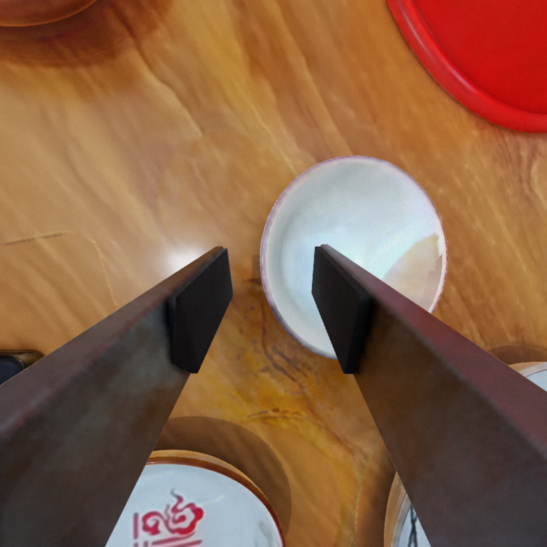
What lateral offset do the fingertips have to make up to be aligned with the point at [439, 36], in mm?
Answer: About 153 millimetres right.
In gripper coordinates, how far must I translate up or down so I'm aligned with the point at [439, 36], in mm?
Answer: The up/down offset of the point at [439, 36] from the tool axis, in the end effector's frame, is 177 millimetres up.
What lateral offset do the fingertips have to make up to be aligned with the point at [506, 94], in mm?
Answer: About 230 millimetres right.
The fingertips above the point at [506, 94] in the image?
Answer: No.
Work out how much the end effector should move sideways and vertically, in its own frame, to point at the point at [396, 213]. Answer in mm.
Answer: It's 88 millimetres right and 29 millimetres up in the gripper's frame.
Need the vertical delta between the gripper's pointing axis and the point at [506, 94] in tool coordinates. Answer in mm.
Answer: 134 millimetres up relative to the gripper axis.
